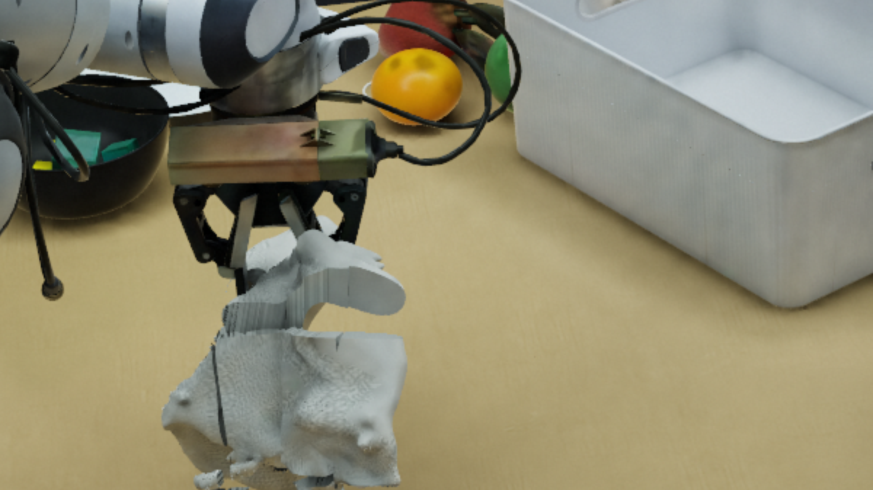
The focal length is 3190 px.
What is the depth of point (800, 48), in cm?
284.8
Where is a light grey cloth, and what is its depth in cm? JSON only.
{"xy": [331, 425], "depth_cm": 218.2}
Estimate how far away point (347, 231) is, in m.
2.294
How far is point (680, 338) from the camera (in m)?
2.511
